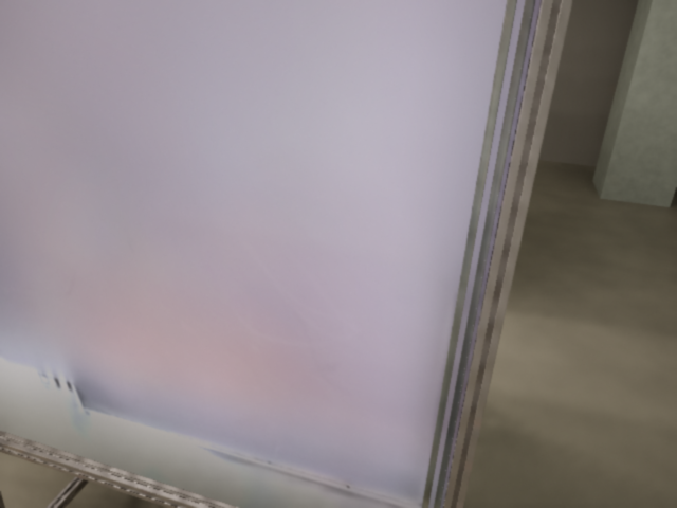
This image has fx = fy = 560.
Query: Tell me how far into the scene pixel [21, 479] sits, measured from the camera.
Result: 1846 millimetres
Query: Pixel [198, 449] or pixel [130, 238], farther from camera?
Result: pixel [198, 449]
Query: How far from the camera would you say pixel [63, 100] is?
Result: 849 millimetres
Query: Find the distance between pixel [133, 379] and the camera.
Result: 1056 millimetres
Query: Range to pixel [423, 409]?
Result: 876 millimetres
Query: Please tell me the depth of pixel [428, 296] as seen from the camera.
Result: 793 millimetres
